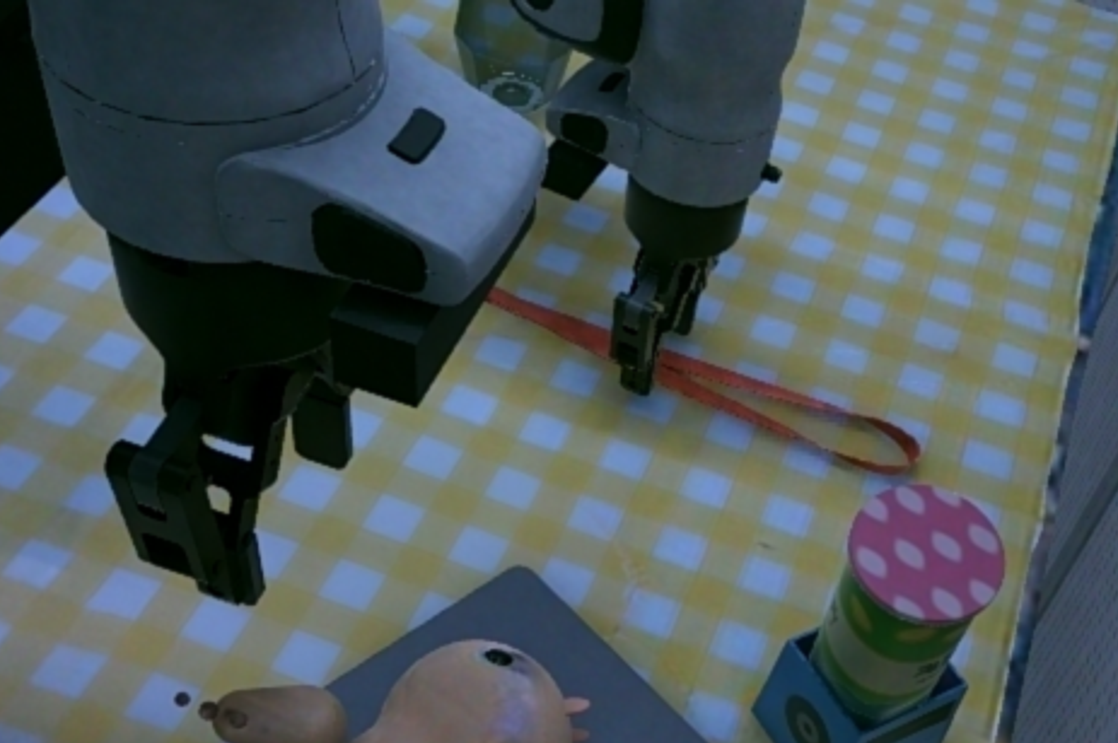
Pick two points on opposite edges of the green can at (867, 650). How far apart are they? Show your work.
Physical size ~ 6.3 cm
Opposite edges: (821, 627), (936, 684)
Apparent size = sqrt((936 - 821)**2 + (684 - 627)**2) = 128 px
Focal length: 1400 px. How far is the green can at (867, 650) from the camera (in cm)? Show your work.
Distance from the camera = focal length * physical size / apparent size = 1400 * 6.3 / 128 = 68.9 cm
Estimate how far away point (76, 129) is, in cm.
35.7
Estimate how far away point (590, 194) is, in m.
1.080
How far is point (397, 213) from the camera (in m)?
0.364
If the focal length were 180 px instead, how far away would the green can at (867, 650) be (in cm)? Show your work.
Distance from the camera = focal length * physical size / apparent size = 180 * 6.3 / 128 = 8.9 cm
